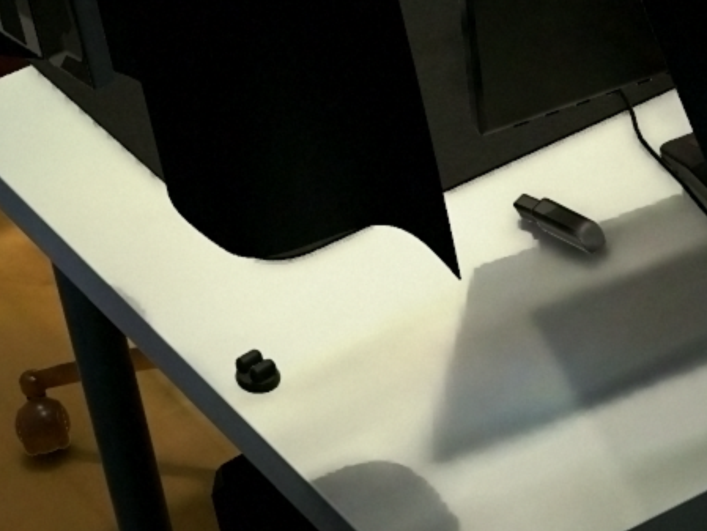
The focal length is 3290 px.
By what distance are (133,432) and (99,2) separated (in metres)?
0.500

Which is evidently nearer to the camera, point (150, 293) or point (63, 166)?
point (150, 293)

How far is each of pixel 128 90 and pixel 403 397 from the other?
457 mm

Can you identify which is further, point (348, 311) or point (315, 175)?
point (348, 311)

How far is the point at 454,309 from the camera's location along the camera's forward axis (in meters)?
2.027

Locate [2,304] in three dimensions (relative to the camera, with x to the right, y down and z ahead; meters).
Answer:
(-0.374, 0.042, 3.517)

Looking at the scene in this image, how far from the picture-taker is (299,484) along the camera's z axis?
6.293 ft

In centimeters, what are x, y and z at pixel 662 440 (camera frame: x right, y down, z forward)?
(17.6, 10.0, 187.9)

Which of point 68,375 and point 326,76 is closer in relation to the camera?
point 326,76

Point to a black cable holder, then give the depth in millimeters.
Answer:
(263, 375), 1986 millimeters

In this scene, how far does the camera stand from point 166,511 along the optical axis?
251.4 centimetres

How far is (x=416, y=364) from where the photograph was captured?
198.4cm

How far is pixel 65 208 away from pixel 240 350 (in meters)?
0.235

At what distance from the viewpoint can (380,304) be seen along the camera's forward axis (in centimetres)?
204.5

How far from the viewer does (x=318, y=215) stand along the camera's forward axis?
1870mm

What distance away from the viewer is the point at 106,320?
240.7cm

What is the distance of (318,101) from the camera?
6.046 feet

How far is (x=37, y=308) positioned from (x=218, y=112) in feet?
5.545
